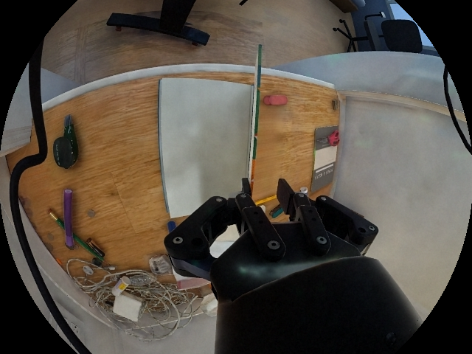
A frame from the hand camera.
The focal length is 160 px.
- L/R of the small white container at (126, 280) w.r.t. gripper: Left.
- TCP lateral offset to the grey notebook at (323, 175): Right by 26.3 cm.
- lateral correction for the hardcover book at (203, 155): Left.
- claw tip to pixel (287, 105) distance: 25.5 cm.
- gripper advance to level with the grey notebook at (323, 175): 29.0 cm.
- closer to TCP (pixel (167, 194)/pixel (140, 209)): Pixel (167, 194).
- Vertical TCP aim correction toward the small white container at (126, 280) (wrist cam): Down.
